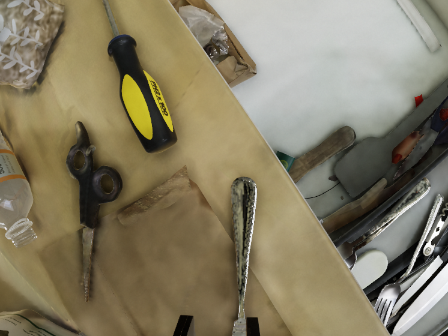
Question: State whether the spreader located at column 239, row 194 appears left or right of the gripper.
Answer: right

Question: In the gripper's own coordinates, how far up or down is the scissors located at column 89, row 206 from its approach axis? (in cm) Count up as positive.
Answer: 5.9

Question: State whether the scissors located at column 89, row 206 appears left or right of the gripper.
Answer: left

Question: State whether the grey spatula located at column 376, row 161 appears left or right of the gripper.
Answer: right

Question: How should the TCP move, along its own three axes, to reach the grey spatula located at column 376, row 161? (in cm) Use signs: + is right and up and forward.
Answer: (20.1, 9.0, 20.7)

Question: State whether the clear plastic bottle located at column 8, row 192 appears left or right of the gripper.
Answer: left

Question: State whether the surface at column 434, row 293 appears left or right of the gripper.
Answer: right

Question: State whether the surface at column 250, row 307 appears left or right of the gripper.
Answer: right

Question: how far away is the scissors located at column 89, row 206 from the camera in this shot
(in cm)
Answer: 20.3

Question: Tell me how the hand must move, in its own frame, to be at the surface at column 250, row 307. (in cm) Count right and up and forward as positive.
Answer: (2.0, -1.6, 5.0)

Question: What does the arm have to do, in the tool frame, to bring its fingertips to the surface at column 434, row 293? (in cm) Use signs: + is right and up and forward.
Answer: (31.6, -12.2, 17.4)

